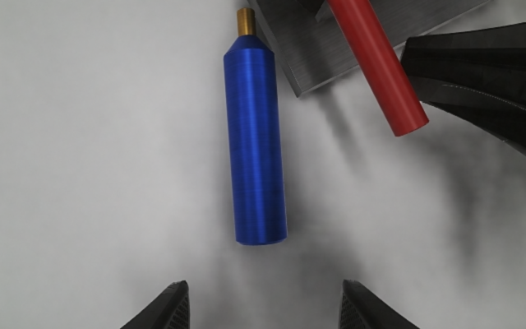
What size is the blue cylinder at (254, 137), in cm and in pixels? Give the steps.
True size ≈ 12.4 cm
Endpoints: (245, 8), (262, 245)
Size in the image = √((262 - 245)² + (245 - 8)²) = 238 px
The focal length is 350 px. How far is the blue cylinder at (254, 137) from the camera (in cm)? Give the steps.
Depth = focal length · true size / size in the image = 350 · 12.4 / 238 = 18.2 cm
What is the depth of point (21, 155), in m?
0.186
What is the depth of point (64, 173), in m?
0.188
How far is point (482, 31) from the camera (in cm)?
10.8
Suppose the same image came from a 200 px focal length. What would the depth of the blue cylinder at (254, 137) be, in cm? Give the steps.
Depth = focal length · true size / size in the image = 200 · 12.4 / 238 = 10.4 cm
